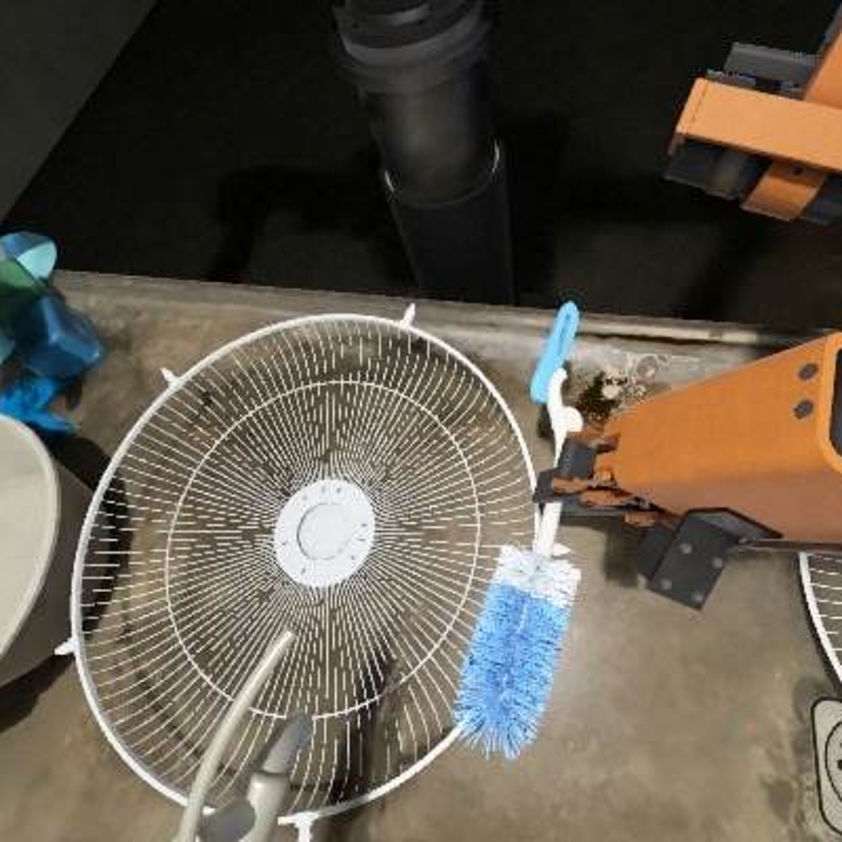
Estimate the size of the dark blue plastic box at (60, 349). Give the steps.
True size ≈ 10.1 cm
Opposite edges: (37, 303), (73, 375)
Apparent size = √((73 - 37)² + (375 - 303)²) = 80 px
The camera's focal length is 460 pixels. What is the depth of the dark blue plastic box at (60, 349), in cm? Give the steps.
Depth = focal length × true size / apparent size = 460 × 10.1 / 80 = 58.1 cm
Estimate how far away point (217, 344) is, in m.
0.596
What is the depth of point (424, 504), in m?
0.471
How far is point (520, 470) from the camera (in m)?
0.467
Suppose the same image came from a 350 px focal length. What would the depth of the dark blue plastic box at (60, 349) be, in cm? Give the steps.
Depth = focal length × true size / apparent size = 350 × 10.1 / 80 = 44.2 cm
